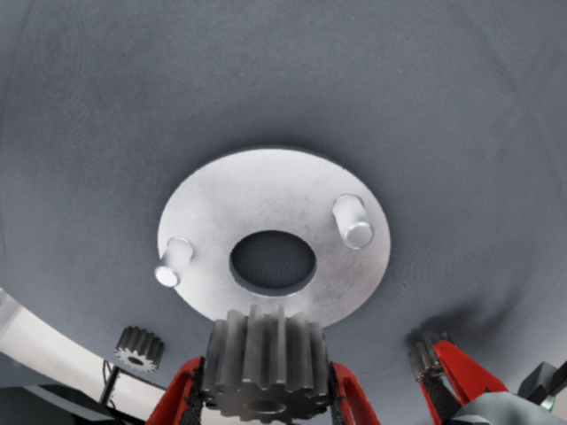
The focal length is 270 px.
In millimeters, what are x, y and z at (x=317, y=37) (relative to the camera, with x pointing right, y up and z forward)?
(15, 77, 101)

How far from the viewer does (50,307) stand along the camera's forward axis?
0.661ft

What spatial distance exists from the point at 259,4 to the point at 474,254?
0.670 ft

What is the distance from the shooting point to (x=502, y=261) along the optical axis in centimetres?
16.7

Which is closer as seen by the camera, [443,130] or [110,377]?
[443,130]

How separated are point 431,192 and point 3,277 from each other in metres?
0.418

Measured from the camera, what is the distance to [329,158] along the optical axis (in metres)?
0.126

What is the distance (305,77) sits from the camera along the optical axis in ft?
0.363

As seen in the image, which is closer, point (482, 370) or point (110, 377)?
point (482, 370)

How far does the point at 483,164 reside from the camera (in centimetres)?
12.9

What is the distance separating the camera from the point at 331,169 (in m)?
0.124

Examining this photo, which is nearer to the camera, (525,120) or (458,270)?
(525,120)

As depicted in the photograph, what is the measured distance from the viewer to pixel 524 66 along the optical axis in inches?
3.81

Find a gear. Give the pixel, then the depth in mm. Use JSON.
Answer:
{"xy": [238, 370], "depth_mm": 80}

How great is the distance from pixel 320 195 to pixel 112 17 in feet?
0.461

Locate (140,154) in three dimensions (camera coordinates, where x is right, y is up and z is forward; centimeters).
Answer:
(-7.5, 3.1, 12.7)

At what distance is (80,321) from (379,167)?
300mm

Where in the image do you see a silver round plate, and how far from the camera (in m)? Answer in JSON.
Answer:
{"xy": [190, 240], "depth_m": 0.144}

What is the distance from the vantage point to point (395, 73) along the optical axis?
0.108m
